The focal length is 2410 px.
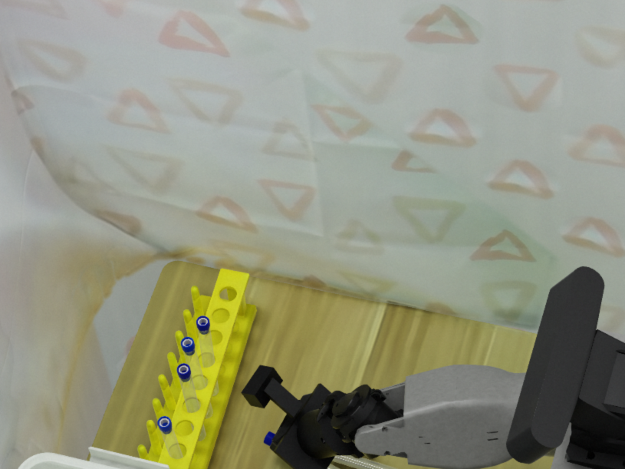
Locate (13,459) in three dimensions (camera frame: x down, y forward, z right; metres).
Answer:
(0.262, 2.810, -0.348)

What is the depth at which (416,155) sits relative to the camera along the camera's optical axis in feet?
9.067

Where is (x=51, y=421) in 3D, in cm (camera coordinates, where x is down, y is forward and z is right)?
(23.1, 298.7, -32.3)

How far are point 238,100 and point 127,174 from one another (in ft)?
0.866

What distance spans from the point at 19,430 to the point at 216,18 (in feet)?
1.812

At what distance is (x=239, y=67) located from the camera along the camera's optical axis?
269.6cm

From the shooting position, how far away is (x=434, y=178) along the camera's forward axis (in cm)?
279.7

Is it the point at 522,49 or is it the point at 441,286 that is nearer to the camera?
the point at 522,49

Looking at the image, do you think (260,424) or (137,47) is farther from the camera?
(260,424)

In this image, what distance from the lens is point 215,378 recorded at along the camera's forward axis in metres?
2.898

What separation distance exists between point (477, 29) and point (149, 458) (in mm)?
720

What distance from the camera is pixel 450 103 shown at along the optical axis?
8.767 ft

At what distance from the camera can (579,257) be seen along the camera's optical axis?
2.891 metres

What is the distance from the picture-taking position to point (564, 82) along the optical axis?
2.608 meters

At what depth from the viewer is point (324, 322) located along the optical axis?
303.7cm

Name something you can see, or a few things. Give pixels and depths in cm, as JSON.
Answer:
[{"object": "blue capped test tube", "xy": [187, 387], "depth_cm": 283.3}]

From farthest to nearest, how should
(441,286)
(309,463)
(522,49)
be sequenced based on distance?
(441,286)
(309,463)
(522,49)

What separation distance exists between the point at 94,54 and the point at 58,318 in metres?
0.428
